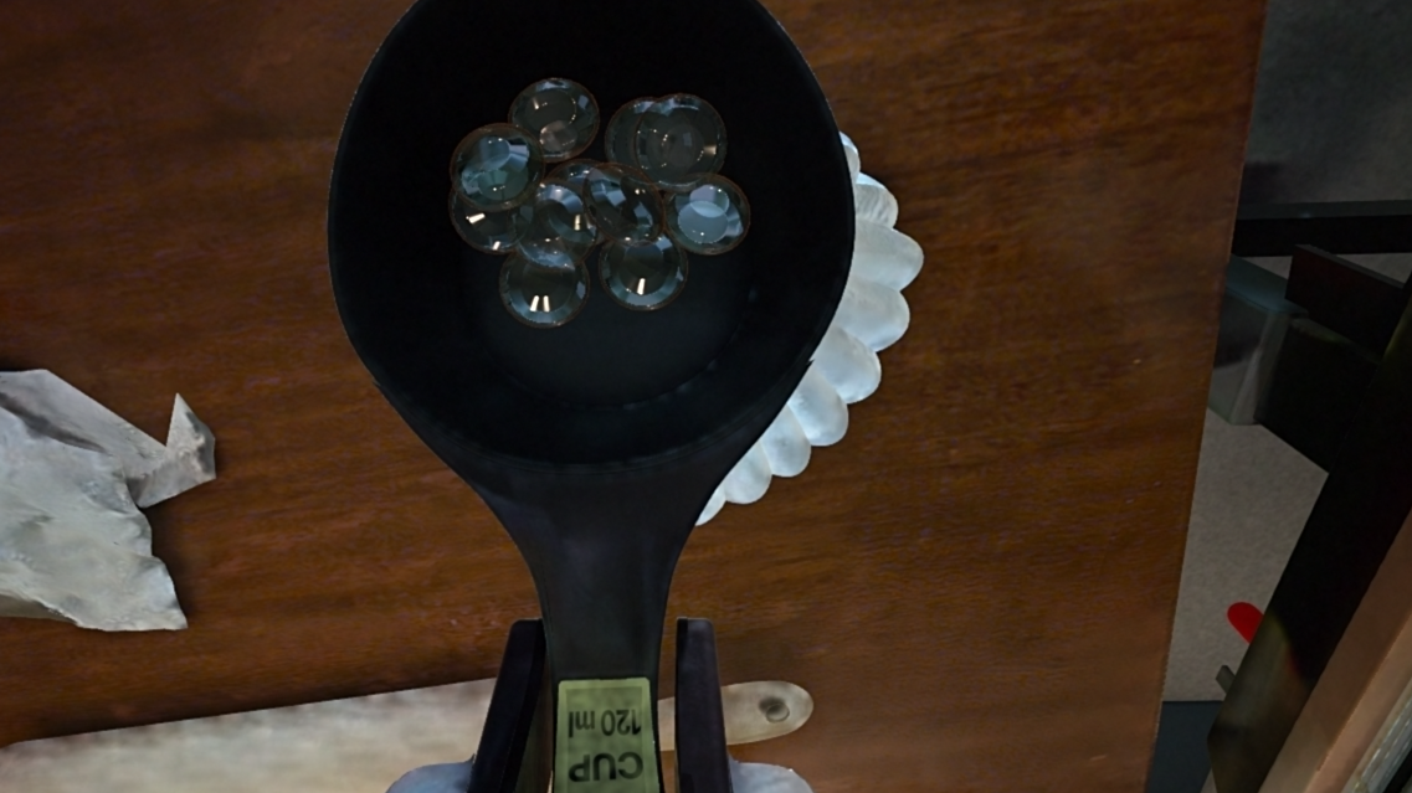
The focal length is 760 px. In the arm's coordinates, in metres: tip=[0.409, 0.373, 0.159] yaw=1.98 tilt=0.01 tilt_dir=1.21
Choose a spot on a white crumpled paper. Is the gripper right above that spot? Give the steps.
White crumpled paper: pixel (54, 470)
Where the gripper would land: (642, 327)
Error right in the picture ≈ -0.205 m
Error up in the picture ≈ -0.042 m
Picture right, in the arm's axes = (cos(yaw), sin(yaw)) = (cos(1.98), sin(1.98)) = (-0.398, 0.917)
Picture up, in the arm's axes = (-sin(yaw), cos(yaw)) = (-0.917, -0.398)
Move = error right * picture right + error up * picture up = -0.205 * (-0.398, 0.917) + (-0.042) * (-0.917, -0.398) = (0.120, -0.171) m
Goal = tip + move = (0.409, 0.373) + (0.120, -0.171) = (0.529, 0.202) m
Distance to move = sqrt(0.120^2 + (-0.171)^2) = 0.209 m
Lined up (within 0.02 m)? 0.209 >= 0.02, so no
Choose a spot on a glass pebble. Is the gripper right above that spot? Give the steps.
Glass pebble: pixel (496, 156)
Where the gripper would land: (642, 327)
Error right in the picture ≈ -0.022 m
Error up in the picture ≈ 0.078 m
Picture right, in the arm's axes = (cos(yaw), sin(yaw)) = (cos(1.98), sin(1.98)) = (-0.398, 0.917)
Picture up, in the arm's axes = (-sin(yaw), cos(yaw)) = (-0.917, -0.398)
Move = error right * picture right + error up * picture up = -0.022 * (-0.398, 0.917) + 0.078 * (-0.917, -0.398) = (-0.063, -0.051) m
Goal = tip + move = (0.409, 0.373) + (-0.063, -0.051) = (0.346, 0.322) m
Distance to move = sqrt((-0.063)^2 + (-0.051)^2) = 0.081 m
Lined up (within 0.02 m)? 0.081 >= 0.02, so no
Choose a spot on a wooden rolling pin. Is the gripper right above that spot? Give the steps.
Wooden rolling pin: pixel (316, 765)
Where the gripper would land: (642, 327)
Error right in the picture ≈ -0.134 m
Error up in the picture ≈ -0.171 m
Picture right, in the arm's axes = (cos(yaw), sin(yaw)) = (cos(1.98), sin(1.98)) = (-0.398, 0.917)
Picture up, in the arm's axes = (-sin(yaw), cos(yaw)) = (-0.917, -0.398)
Move = error right * picture right + error up * picture up = -0.134 * (-0.398, 0.917) + (-0.171) * (-0.917, -0.398) = (0.210, -0.055) m
Goal = tip + move = (0.409, 0.373) + (0.210, -0.055) = (0.619, 0.318) m
Distance to move = sqrt(0.210^2 + (-0.055)^2) = 0.217 m
Lined up (within 0.02 m)? 0.217 >= 0.02, so no
